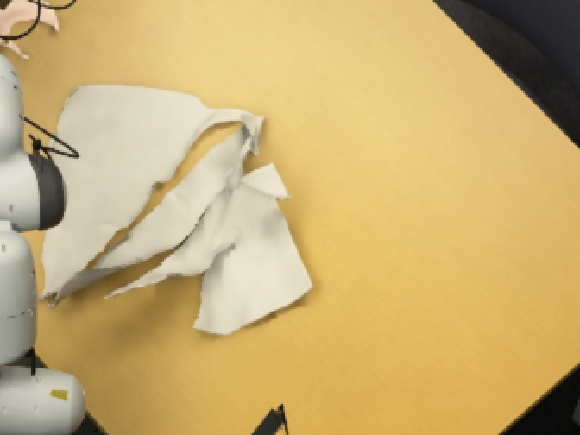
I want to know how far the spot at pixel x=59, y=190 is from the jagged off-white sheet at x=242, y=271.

0.53 m

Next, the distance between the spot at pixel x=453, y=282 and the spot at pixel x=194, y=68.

0.58 m

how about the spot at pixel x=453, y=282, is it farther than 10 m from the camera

no

